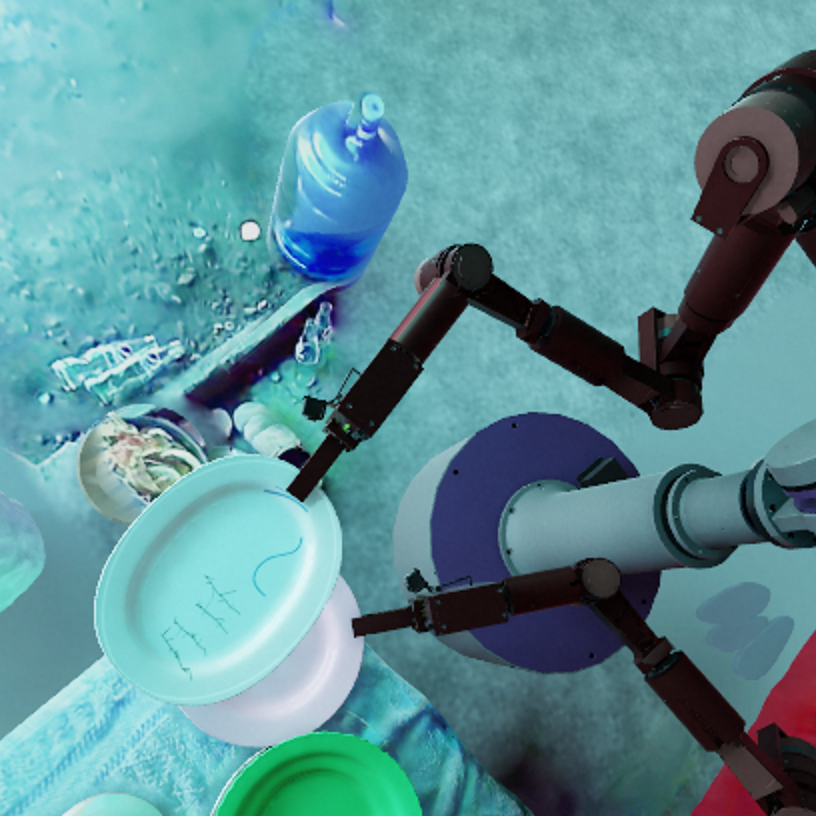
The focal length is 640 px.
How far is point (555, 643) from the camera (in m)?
1.32
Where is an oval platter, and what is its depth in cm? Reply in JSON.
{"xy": [197, 601], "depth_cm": 63.5}
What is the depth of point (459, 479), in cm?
132.9
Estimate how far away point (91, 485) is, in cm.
134.6
